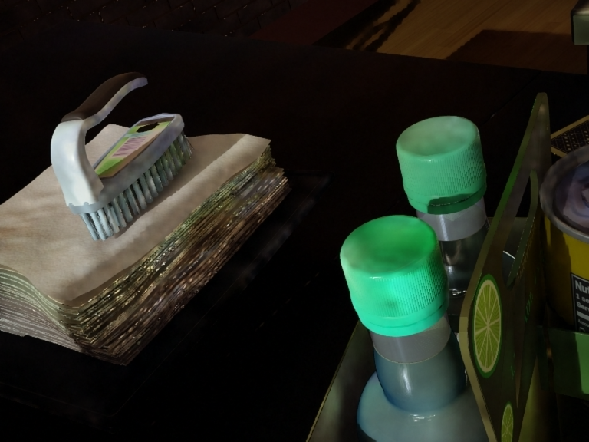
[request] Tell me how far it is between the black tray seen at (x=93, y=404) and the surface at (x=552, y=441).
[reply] Roughly 0.217 meters.
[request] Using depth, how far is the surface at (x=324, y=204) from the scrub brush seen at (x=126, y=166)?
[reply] That's roughly 0.163 meters.
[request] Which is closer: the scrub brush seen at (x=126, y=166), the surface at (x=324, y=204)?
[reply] The nearer one is the scrub brush seen at (x=126, y=166).
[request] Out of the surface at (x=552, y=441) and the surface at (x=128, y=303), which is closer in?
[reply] The surface at (x=552, y=441) is nearer.
